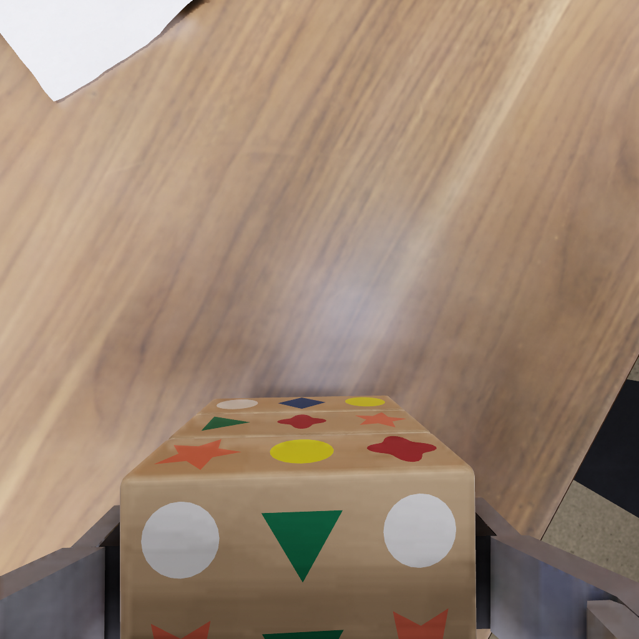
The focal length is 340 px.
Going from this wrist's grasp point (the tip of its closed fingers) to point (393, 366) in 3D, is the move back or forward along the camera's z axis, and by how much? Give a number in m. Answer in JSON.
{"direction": "forward", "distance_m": 0.072}

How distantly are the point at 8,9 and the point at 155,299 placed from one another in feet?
0.45

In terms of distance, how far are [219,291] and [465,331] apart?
0.369 feet

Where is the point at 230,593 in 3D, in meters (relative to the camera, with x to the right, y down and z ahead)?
(-0.014, 0.042, 0.052)

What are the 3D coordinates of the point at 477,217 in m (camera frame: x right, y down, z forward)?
(0.072, -0.047, 0.157)

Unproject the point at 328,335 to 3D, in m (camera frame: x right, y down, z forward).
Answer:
(0.004, 0.007, 0.153)

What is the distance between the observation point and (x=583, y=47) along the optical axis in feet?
0.52

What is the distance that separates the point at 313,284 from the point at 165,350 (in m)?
0.07

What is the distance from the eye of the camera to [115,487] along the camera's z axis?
0.15 m

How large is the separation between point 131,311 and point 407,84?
0.16 meters

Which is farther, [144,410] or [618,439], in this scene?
[618,439]

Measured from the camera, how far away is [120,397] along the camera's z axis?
14.9cm

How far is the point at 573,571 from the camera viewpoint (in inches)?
2.16

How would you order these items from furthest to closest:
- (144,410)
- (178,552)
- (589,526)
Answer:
1. (589,526)
2. (144,410)
3. (178,552)

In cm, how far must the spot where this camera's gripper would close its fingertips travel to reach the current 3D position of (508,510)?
12.2

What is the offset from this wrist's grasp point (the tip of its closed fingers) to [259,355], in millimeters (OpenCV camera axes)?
(-23, -34, 69)

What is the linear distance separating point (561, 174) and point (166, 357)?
19.8 cm

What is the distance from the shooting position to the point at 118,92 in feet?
0.49

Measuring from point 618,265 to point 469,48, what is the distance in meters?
0.12

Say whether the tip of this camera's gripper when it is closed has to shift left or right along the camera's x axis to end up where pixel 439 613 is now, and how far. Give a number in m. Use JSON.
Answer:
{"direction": "right", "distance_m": 0.023}

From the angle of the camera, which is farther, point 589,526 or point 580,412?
point 589,526

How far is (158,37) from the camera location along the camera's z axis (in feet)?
0.50

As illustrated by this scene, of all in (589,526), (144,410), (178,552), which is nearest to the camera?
(178,552)

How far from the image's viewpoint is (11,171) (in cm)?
14.8

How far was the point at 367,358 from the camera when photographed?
0.15m

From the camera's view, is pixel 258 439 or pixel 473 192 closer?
pixel 258 439

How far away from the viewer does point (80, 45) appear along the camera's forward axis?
0.15 meters
